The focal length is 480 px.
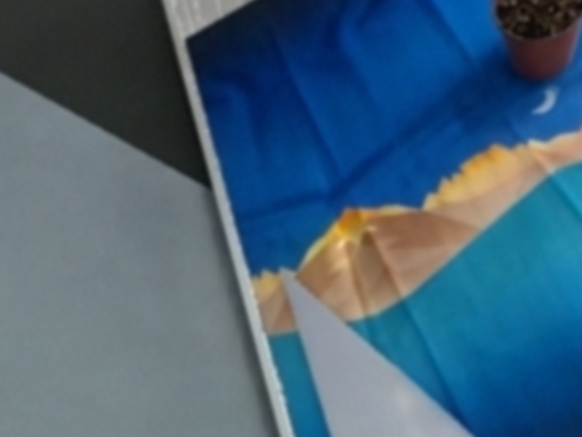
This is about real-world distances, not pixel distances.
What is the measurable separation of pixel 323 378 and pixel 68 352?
26.2 centimetres

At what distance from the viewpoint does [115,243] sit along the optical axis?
59.6cm

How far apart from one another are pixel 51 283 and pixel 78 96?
0.696 m

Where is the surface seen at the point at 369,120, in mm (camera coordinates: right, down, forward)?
(121, -138, 679)

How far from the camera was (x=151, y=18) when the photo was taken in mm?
1082

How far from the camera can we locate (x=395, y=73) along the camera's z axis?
682 mm

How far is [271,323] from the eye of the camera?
655mm

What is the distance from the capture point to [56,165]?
58.7cm

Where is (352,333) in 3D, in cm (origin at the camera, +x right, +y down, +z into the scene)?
(8.3, 14.4, 58.8)

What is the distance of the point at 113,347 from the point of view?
1.693 ft

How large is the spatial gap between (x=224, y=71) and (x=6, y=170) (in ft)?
1.317

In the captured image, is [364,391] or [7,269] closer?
[7,269]

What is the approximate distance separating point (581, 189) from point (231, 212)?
0.490 metres

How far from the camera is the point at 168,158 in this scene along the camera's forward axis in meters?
0.933

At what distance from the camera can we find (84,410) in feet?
1.497
